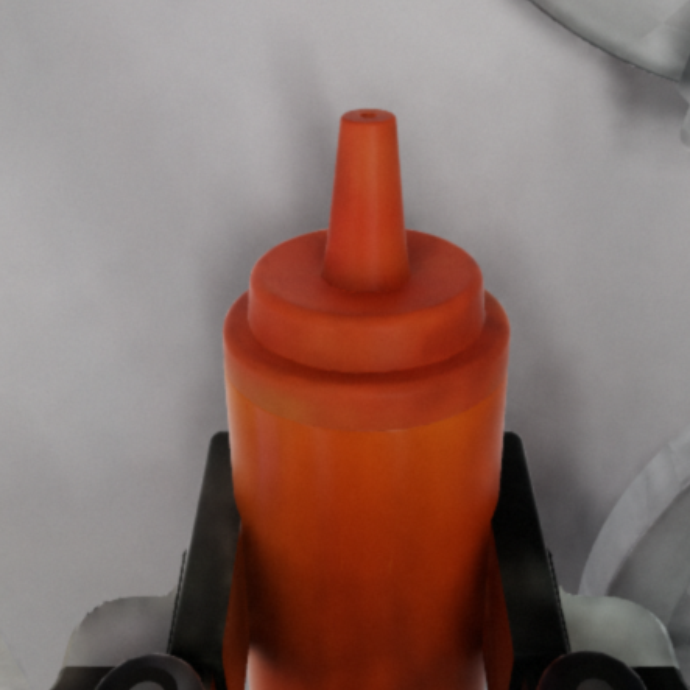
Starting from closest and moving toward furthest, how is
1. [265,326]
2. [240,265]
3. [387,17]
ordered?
[265,326]
[387,17]
[240,265]

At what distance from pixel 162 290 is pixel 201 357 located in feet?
0.045

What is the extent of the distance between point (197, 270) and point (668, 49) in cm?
7.8

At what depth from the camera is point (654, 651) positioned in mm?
113

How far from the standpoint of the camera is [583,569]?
0.181 metres

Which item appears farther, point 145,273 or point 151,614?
point 145,273

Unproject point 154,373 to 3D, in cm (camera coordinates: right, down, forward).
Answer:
(-3.2, 0.5, 16.7)

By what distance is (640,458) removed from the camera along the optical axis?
0.553 feet

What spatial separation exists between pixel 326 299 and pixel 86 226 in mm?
61

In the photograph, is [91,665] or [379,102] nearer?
[91,665]

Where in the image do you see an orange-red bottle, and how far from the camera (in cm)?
(411, 500), 11.2 cm

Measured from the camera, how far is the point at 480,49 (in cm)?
13.7

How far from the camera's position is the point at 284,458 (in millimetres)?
112

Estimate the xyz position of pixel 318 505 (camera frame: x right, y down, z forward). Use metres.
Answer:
(-0.003, 0.018, 0.112)

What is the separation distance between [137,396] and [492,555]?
74 millimetres

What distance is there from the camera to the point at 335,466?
0.358ft

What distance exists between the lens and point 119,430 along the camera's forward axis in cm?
17.3

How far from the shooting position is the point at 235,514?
12.6 cm
